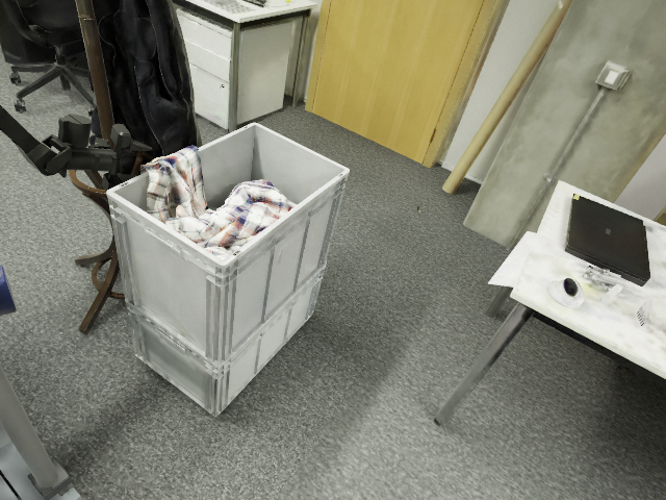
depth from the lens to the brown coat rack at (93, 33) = 3.9 ft.
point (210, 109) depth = 9.4 ft.
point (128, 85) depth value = 4.5 ft.
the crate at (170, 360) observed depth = 4.9 ft.
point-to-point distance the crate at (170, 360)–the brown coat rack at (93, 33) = 3.3 ft.
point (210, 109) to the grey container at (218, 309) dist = 6.8 ft.
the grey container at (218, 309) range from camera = 3.8 ft.
